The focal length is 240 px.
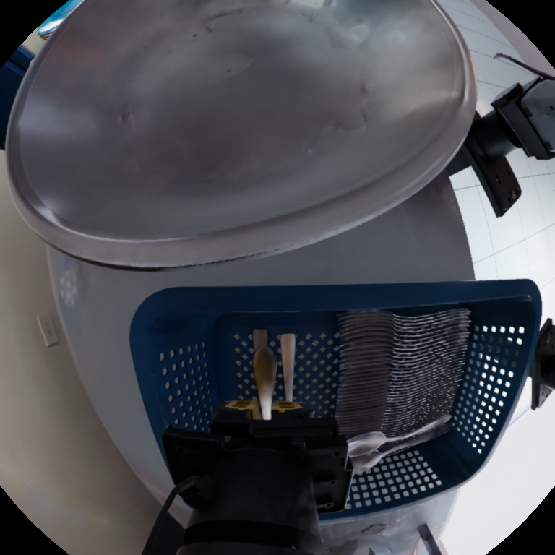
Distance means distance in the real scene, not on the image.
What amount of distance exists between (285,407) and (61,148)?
1.184 feet

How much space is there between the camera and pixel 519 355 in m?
0.16

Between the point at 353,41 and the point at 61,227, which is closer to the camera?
the point at 61,227

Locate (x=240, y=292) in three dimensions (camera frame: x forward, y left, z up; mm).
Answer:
(145, 23, -9)

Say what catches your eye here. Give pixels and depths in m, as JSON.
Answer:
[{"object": "tablespoon", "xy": [363, 448], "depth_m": 0.221}]

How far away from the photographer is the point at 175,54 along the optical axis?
0.23 meters

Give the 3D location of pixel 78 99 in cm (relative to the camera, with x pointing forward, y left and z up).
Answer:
(18.5, 28.3, 25.3)

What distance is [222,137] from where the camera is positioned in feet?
0.80

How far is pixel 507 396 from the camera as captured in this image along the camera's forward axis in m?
0.16

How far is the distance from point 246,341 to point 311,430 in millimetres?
161

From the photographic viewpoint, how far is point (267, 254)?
0.12m

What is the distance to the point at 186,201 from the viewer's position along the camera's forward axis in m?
0.20

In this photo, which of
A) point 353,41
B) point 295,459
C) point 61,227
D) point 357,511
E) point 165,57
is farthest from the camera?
point 165,57

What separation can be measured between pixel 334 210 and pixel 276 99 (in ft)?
0.73

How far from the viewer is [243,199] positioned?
19.1 cm

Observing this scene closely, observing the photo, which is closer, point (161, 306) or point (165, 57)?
point (161, 306)

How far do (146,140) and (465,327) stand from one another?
1.574ft

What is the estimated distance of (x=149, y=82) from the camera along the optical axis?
239 millimetres
